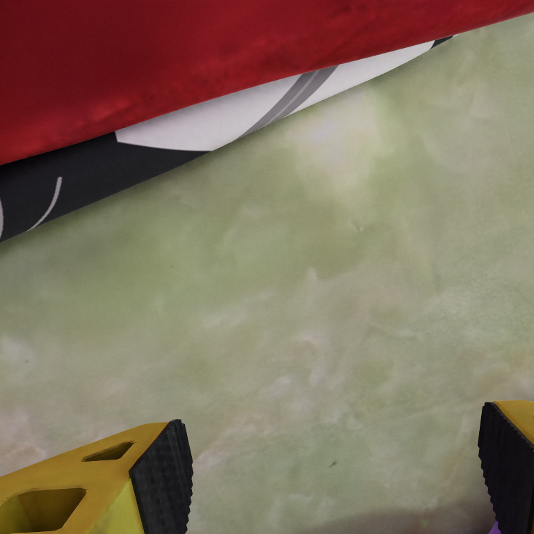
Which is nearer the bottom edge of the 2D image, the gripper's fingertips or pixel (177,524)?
pixel (177,524)

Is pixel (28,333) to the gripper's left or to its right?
left

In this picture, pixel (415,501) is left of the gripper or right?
right

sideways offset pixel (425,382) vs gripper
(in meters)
right 0.04m

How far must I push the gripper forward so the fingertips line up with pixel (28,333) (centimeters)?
~11cm

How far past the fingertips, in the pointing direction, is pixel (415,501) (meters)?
~0.07m

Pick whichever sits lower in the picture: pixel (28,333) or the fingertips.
the fingertips

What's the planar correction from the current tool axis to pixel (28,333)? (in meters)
left 0.11m / down 0.05m

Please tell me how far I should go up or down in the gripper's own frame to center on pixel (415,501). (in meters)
down 0.11m

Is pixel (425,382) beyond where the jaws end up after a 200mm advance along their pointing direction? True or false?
false

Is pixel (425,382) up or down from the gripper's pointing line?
down

